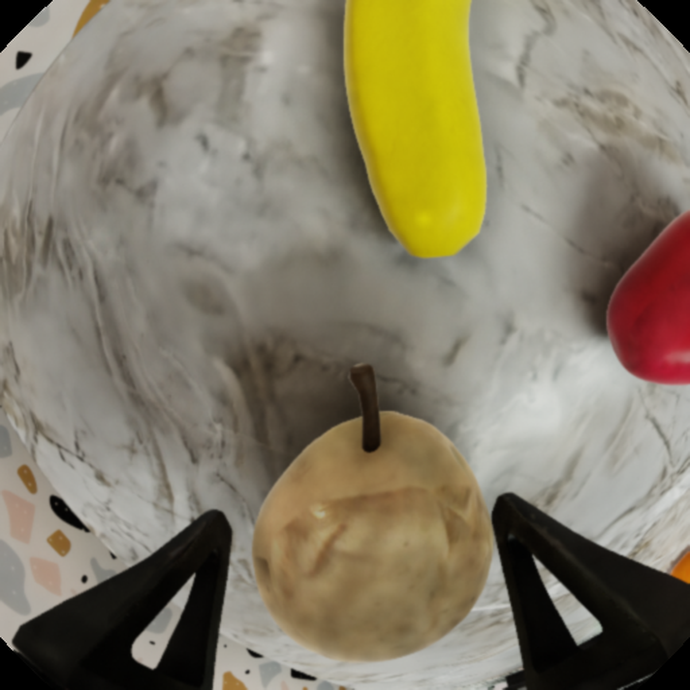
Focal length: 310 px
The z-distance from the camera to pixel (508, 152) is 70 mm.
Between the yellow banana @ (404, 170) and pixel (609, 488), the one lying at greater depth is pixel (609, 488).
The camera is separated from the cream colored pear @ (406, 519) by 52 mm.
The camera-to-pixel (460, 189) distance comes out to 54 mm.
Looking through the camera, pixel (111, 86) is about 66 mm away.
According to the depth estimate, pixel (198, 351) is 93 mm from the camera.
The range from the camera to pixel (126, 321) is 92 mm.
